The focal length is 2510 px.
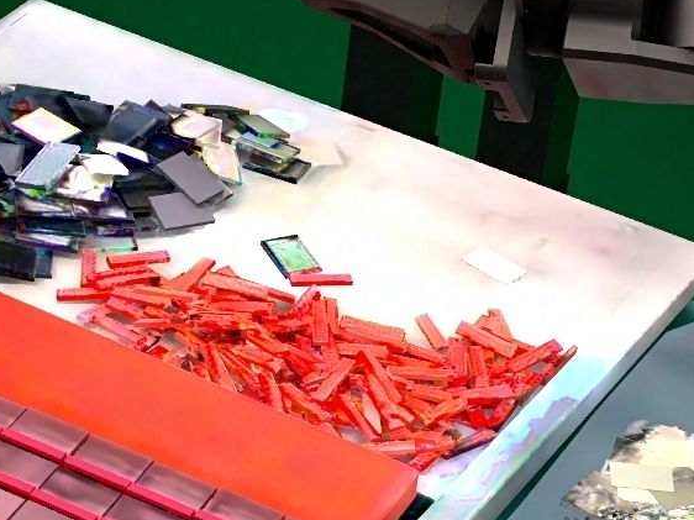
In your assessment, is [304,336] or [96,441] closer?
[96,441]

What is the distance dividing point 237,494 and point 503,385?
0.15m

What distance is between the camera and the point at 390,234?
1.23 m

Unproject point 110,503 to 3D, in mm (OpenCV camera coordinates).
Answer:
(-96, 98, 1016)

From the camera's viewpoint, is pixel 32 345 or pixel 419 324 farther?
pixel 419 324

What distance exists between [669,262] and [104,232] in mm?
278

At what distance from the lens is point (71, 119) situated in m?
1.25

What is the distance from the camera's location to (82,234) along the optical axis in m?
1.19

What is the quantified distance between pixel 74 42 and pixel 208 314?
27.8cm

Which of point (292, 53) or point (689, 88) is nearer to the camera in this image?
point (689, 88)

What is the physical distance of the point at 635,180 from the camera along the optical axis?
110.82 inches

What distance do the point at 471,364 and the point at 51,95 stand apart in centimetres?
27.7

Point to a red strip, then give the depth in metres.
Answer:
(208,353), 1.118 metres

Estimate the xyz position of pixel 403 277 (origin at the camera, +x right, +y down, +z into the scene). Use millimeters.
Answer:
(27, 8, 1205)

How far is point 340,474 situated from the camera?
1042 mm

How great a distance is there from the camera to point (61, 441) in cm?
104.3

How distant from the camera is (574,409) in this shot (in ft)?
3.71

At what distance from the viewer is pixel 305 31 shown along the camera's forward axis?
301.4 cm
